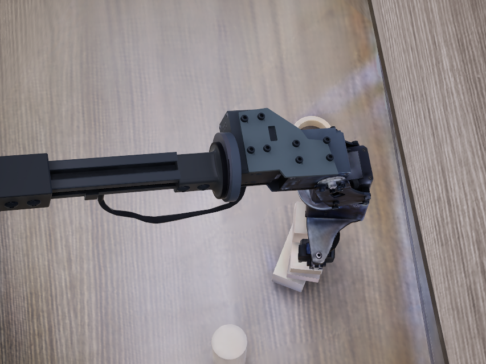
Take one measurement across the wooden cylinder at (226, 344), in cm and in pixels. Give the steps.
True size ~ 2.9 cm
Edges: (211, 344), (247, 344)
Size in the image = 247 - 211 = 36 px
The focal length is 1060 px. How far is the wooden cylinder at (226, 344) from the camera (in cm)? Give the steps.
Depth = focal length * true size / size in the image = 1060 * 2.9 / 36 = 85.4 cm
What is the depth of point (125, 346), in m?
0.963
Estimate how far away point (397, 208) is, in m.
1.019
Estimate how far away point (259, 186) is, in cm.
101.9
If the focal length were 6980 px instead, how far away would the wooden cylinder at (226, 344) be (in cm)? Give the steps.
Depth = focal length * true size / size in the image = 6980 * 2.9 / 36 = 562.3 cm
